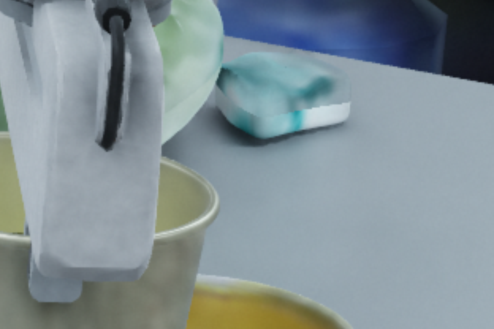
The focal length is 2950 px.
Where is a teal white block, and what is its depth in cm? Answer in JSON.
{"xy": [307, 97], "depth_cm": 205.6}
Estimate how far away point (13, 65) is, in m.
1.013
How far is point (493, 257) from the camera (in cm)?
182.7
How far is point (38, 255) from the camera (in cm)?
91.6
